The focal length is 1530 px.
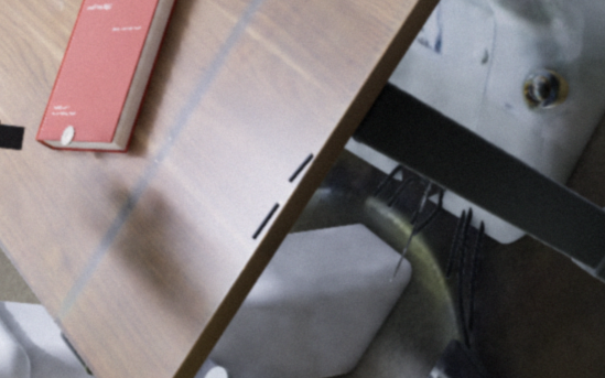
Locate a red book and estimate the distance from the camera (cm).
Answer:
(109, 8), 183.0 cm

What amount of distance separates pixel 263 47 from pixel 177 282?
26.9 centimetres

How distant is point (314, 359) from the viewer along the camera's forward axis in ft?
8.404

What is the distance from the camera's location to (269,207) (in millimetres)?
1552

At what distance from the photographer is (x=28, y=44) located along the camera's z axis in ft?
6.601

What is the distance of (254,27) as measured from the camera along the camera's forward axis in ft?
5.508

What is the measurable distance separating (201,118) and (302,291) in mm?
849

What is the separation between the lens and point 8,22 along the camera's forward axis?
207.1 cm

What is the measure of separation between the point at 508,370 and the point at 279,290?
38.7cm

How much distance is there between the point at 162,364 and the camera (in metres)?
1.582

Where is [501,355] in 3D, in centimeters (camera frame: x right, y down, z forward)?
(31.2, 26.1, 240.4)

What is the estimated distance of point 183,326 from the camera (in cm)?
158.0

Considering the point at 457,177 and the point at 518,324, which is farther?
the point at 518,324

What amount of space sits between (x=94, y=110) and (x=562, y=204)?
1.810 ft

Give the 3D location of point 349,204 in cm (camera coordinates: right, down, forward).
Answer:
(8.6, 2.8, 277.0)

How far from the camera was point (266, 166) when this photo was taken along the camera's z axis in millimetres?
1579
